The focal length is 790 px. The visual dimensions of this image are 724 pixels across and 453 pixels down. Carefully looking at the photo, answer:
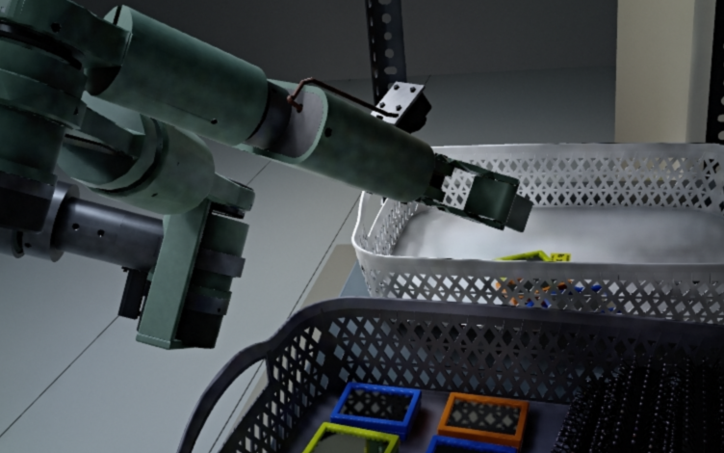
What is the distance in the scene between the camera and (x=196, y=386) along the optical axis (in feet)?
7.247

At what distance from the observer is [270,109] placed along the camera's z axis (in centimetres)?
42.9

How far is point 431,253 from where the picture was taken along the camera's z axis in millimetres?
752

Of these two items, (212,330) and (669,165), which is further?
(669,165)

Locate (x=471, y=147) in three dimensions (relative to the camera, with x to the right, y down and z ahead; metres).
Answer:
(0.114, -0.082, 0.820)

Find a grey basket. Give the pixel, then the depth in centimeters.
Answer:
(640, 327), 49.9 centimeters

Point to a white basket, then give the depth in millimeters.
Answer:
(445, 263), 593 millimeters

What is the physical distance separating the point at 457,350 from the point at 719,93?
48.1cm

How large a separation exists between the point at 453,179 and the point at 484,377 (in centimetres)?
33.1

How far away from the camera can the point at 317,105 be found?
0.423 metres

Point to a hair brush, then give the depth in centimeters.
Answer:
(697, 441), 41.3 centimeters

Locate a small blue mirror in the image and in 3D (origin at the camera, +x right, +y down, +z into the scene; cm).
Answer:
[367,401], at (0.4, 11.8, 53.2)

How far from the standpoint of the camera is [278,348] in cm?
51.4

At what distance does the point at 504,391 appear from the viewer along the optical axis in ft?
1.764

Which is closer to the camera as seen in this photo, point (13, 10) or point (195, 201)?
point (13, 10)

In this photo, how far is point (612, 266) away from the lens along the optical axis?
562 mm

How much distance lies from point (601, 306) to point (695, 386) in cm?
13.0

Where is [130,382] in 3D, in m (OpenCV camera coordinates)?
(-0.665, 0.447, 2.267)

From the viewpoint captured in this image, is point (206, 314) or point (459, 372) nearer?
point (459, 372)

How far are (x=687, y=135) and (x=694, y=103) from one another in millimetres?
76

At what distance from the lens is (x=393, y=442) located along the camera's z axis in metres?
0.486
